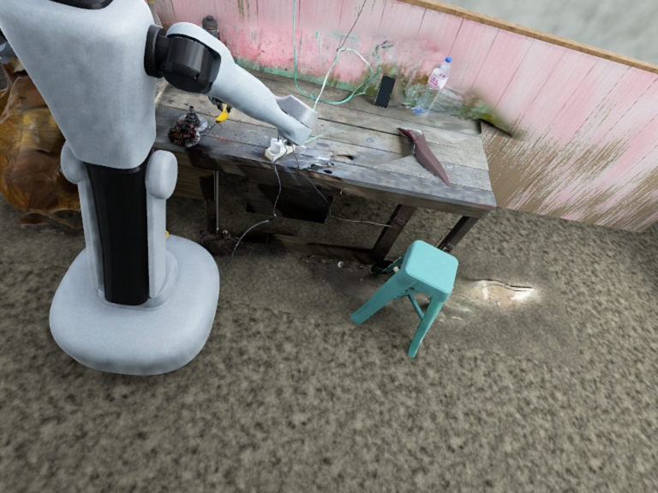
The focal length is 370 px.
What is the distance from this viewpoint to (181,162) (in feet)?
4.879

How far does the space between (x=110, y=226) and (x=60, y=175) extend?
799 mm

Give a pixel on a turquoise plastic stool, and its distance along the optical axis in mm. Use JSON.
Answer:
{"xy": [427, 279], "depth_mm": 1532}

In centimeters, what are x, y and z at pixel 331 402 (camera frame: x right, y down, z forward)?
(0.9, 68.1, 159.3)

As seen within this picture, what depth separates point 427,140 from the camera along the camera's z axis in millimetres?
1867

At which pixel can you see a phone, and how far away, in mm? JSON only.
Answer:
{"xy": [385, 97], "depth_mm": 1910}

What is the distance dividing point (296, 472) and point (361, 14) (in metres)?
1.936

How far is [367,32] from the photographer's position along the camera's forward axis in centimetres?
169.7

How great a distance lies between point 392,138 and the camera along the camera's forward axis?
5.915 ft

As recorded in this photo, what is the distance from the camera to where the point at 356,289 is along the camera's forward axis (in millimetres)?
1958

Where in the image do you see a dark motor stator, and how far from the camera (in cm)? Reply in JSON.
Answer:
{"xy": [177, 139], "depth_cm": 140.6}

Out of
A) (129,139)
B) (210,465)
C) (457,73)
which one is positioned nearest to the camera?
(129,139)

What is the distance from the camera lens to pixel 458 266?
7.339 feet

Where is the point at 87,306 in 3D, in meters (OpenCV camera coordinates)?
(-0.855, 0.214, 1.297)

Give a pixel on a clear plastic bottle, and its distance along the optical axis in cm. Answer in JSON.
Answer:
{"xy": [430, 87], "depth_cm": 183.3}

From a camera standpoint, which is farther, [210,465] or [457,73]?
[457,73]

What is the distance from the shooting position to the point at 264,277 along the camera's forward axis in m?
1.860

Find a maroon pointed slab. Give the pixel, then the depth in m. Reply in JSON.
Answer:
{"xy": [429, 160], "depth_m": 1.703}

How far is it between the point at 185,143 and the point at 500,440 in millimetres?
1883

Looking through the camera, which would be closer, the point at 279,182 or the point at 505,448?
the point at 279,182

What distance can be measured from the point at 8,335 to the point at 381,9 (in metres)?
2.052

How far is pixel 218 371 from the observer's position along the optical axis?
5.096 ft
